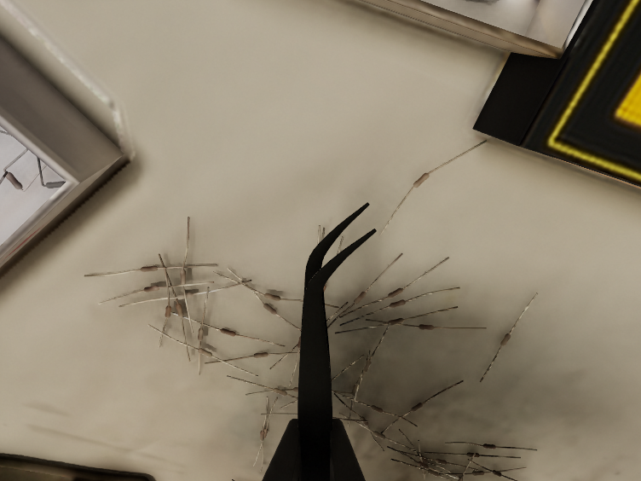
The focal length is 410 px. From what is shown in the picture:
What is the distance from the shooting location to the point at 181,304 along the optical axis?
18.1 centimetres

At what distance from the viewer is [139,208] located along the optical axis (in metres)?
0.160

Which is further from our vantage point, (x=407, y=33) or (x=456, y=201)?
(x=456, y=201)

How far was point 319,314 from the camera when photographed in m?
0.091

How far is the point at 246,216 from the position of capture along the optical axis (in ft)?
0.530

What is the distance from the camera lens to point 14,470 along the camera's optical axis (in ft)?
0.733

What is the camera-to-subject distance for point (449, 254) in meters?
0.170

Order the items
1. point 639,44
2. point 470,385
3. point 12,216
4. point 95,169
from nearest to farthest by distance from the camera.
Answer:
point 639,44 → point 95,169 → point 12,216 → point 470,385

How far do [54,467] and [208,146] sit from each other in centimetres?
21.0

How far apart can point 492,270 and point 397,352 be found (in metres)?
0.059

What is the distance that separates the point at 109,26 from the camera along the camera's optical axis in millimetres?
131

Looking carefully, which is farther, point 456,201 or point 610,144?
point 456,201

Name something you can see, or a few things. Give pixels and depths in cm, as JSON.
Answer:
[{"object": "black tweezers", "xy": [319, 377], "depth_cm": 10.3}]

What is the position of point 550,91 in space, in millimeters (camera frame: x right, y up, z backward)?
(60, 39, -106)

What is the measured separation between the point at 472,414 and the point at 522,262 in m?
0.095

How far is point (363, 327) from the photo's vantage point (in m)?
0.188

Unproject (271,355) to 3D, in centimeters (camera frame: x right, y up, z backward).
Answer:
(-2.4, -5.5, -19.6)

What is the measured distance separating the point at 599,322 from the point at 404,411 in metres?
0.104
